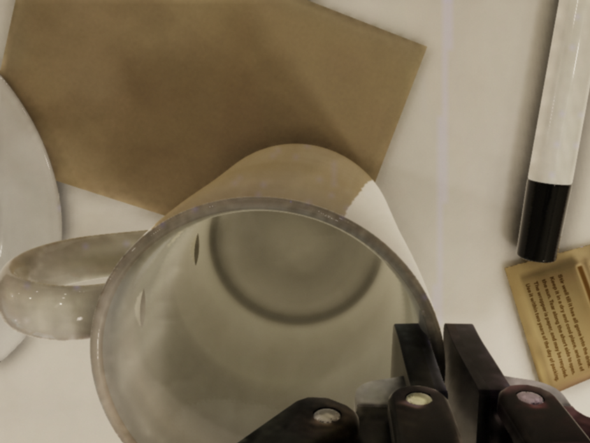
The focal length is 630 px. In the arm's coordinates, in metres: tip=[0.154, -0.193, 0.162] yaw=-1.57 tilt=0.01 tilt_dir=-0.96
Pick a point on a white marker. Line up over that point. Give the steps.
White marker: pixel (569, 53)
Going straight down, the gripper lands at: (382, 243)
Gap right in the picture ~ 0.073 m
Gap up in the picture ~ 0.081 m
Picture right, in the arm's axes = (cos(yaw), sin(yaw)) = (cos(-1.57), sin(-1.57)) = (0.001, -1.000)
Picture up, in the arm's axes = (-sin(yaw), cos(yaw)) = (1.000, 0.001)
Move = gap right * picture right + gap up * picture up = 0.073 * (0.001, -1.000) + 0.081 * (1.000, 0.001) = (0.081, -0.073) m
Goal = tip + move = (0.154, -0.193) + (0.081, -0.073) = (0.235, -0.266) m
Length of the move = sqrt(0.081**2 + (-0.073)**2) = 0.109 m
Lined up to begin with (within 0.02 m)? 0.109 >= 0.02, so no
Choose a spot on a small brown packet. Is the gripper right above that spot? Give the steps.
Small brown packet: pixel (571, 322)
Going straight down, the gripper lands at: (382, 243)
Gap right in the picture ~ 0.095 m
Gap up in the picture ~ -0.043 m
Picture right, in the arm's axes = (cos(yaw), sin(yaw)) = (cos(-1.57), sin(-1.57)) = (0.001, -1.000)
Picture up, in the arm's axes = (-sin(yaw), cos(yaw)) = (1.000, 0.001)
Move = gap right * picture right + gap up * picture up = 0.095 * (0.001, -1.000) + (-0.043) * (1.000, 0.001) = (-0.043, -0.095) m
Goal = tip + move = (0.154, -0.193) + (-0.043, -0.095) = (0.111, -0.288) m
Length of the move = sqrt((-0.043)**2 + (-0.095)**2) = 0.104 m
Lined up (within 0.02 m)? 0.104 >= 0.02, so no
